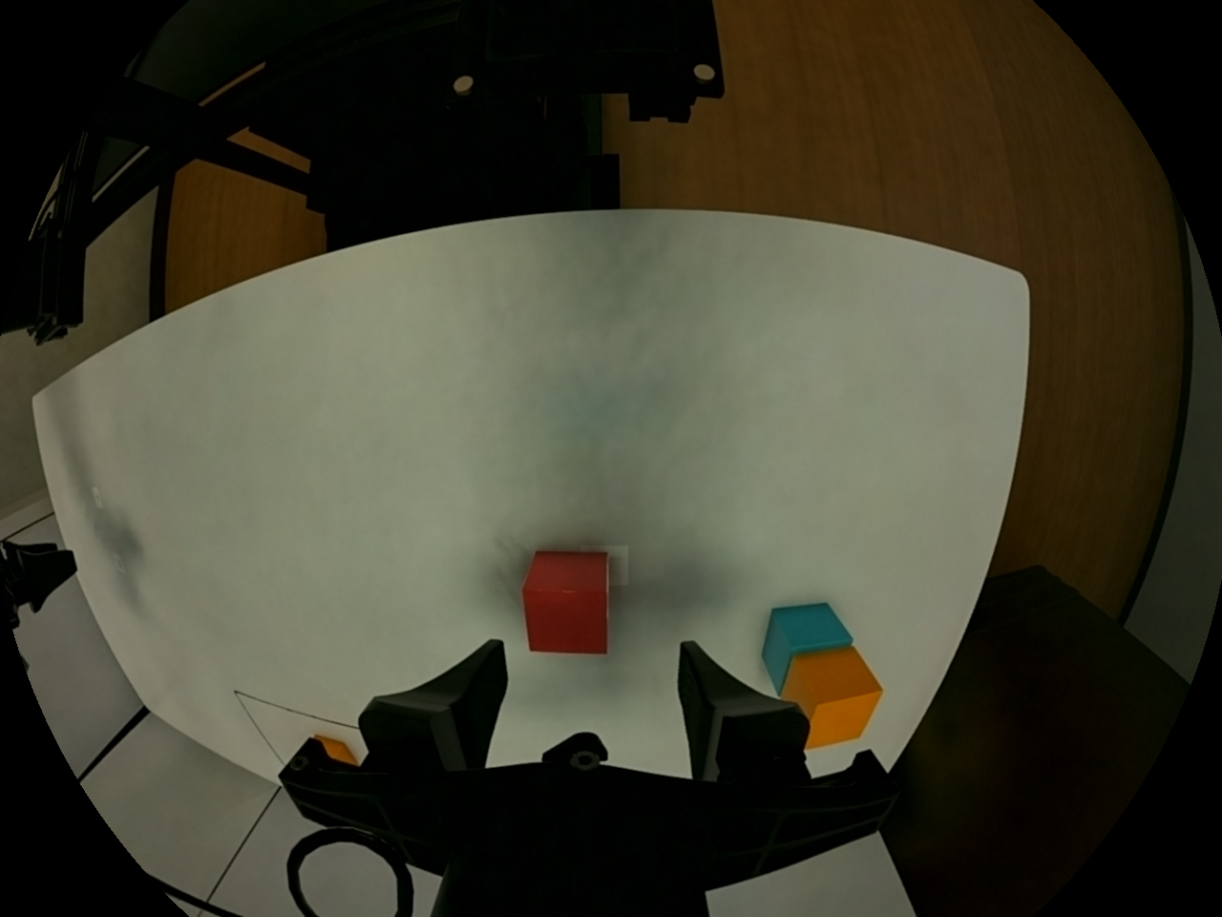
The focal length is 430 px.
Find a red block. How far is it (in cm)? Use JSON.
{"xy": [567, 626], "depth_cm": 19.8}
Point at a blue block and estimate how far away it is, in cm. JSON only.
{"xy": [820, 621], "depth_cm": 22.3}
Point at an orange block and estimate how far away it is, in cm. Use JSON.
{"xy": [837, 684], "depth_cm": 17.7}
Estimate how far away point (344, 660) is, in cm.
26.3
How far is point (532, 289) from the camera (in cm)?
19.4
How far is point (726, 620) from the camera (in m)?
0.244
